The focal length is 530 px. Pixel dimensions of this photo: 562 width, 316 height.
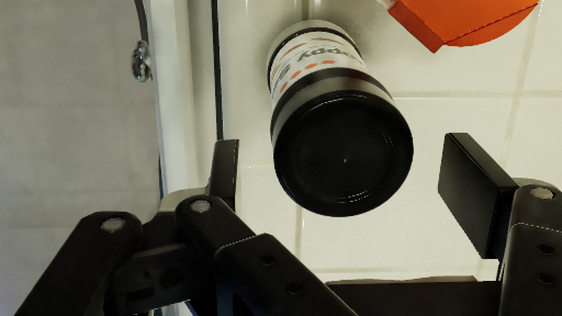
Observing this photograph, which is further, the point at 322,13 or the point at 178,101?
the point at 178,101

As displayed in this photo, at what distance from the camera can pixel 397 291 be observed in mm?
98

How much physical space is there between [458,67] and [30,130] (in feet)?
3.887

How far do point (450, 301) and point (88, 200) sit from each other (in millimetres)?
1338

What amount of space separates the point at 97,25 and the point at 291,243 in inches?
38.85

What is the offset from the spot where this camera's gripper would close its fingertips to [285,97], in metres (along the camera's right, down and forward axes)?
(-0.017, -0.020, 0.008)

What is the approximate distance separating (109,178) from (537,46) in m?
1.180

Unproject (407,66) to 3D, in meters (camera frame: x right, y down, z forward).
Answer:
(0.063, -0.046, 0.266)

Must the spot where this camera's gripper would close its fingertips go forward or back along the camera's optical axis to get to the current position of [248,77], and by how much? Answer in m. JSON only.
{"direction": "forward", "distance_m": 0.090}

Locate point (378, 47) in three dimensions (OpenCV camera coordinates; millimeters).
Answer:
(47, -54, 261)

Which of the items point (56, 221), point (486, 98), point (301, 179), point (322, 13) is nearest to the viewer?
point (301, 179)

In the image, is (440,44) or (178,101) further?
(178,101)

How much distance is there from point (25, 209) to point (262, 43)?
1.259m

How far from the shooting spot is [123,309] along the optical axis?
0.379ft

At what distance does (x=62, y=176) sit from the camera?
1.298 m

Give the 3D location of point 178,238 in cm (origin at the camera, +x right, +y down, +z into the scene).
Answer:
(-2.3, 1.8, 11.8)

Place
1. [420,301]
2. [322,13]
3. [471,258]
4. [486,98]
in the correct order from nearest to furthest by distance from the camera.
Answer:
[420,301], [322,13], [486,98], [471,258]

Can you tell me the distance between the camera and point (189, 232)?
0.112m

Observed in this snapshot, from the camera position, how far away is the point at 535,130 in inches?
11.19

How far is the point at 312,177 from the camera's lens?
0.170 meters

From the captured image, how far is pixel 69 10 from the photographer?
44.52 inches

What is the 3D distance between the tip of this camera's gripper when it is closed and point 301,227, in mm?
139

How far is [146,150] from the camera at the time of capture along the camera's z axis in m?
1.278

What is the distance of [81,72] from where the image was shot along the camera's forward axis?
1190 mm

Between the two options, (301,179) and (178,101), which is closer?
(301,179)

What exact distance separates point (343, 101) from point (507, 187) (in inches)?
2.05

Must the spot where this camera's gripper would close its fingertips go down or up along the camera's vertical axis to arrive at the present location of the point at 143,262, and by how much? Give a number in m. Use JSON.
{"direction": "down", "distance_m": 0.023}
